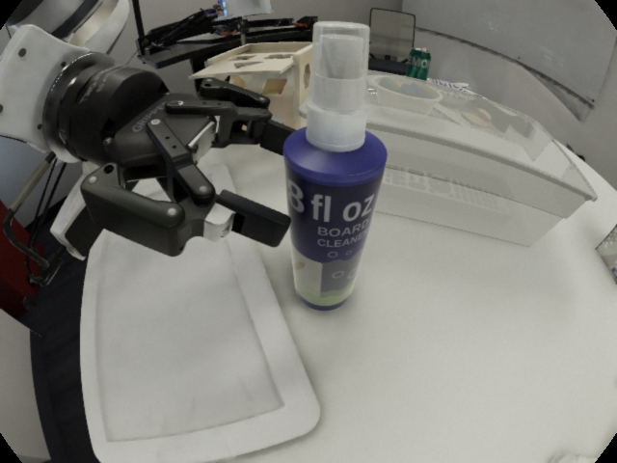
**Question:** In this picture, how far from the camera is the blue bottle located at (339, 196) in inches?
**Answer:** 4.3 in

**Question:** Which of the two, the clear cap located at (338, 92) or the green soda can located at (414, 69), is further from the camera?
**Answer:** the green soda can

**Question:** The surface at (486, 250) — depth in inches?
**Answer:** 9.5 in

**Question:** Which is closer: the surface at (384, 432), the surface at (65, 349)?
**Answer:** the surface at (384, 432)

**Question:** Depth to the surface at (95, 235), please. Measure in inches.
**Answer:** 6.4 in

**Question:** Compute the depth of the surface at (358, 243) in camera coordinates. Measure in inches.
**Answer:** 5.5 in

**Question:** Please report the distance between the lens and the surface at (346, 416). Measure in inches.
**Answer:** 5.8 in

